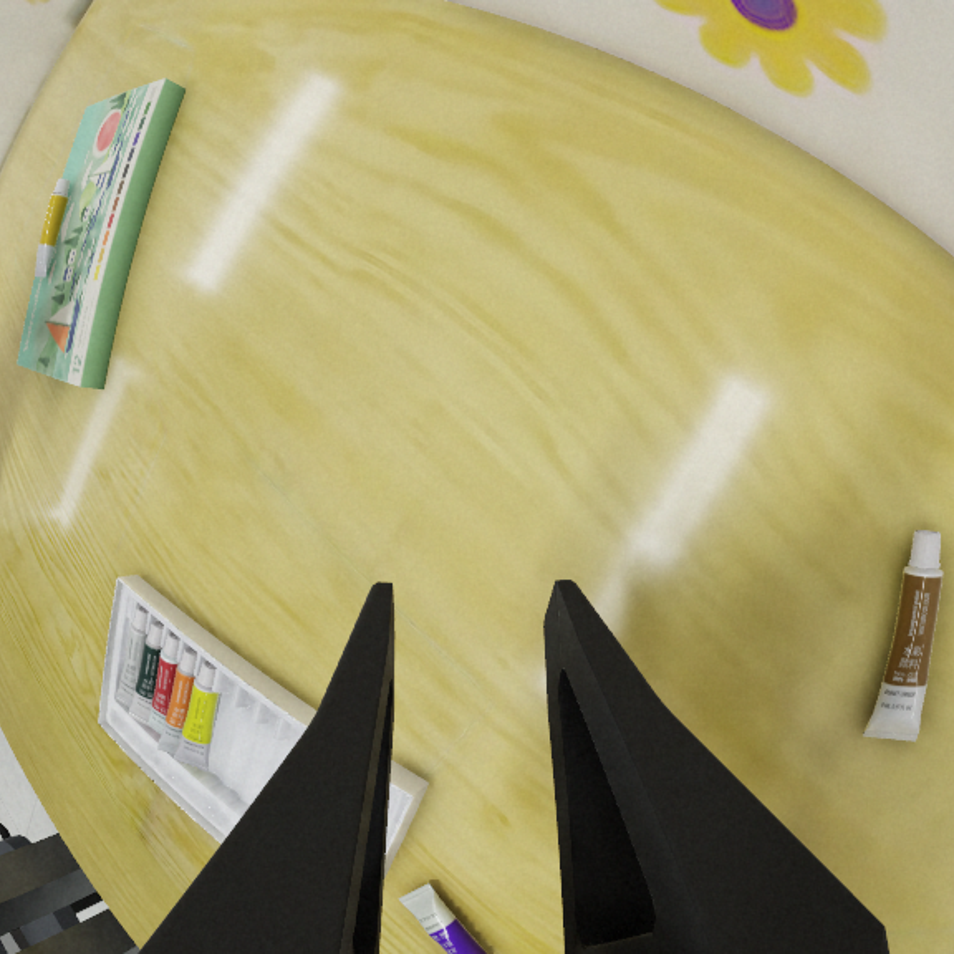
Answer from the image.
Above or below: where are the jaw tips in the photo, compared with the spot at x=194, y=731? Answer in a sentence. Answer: The jaw tips appear above the spot at x=194, y=731 in the photo.
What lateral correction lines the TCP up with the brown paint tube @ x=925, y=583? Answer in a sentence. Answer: The left/right displacement of the brown paint tube @ x=925, y=583 relative to the tool tip is 129 mm right.
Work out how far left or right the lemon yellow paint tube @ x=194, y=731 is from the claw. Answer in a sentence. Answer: Measured sideways from the fingers, the position of the lemon yellow paint tube @ x=194, y=731 is 114 mm left.
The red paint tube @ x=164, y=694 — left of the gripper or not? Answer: yes
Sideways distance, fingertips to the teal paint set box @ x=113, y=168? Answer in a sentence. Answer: To line the gripper up with the teal paint set box @ x=113, y=168, it needs to move 185 mm left.
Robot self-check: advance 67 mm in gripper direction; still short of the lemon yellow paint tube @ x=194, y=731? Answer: no
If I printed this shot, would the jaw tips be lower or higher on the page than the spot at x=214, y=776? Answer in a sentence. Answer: In the shot, the jaw tips appear higher than the spot at x=214, y=776.
